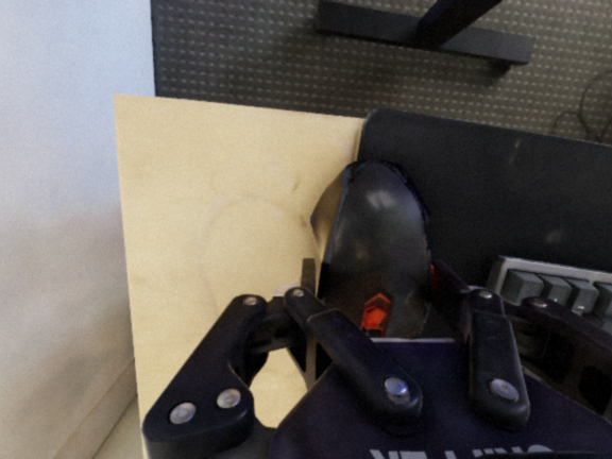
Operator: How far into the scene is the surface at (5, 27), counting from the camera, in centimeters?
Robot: 44.0 cm
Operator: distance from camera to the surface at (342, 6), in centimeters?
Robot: 74.0 cm
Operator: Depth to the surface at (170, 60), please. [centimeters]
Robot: 84.1 cm
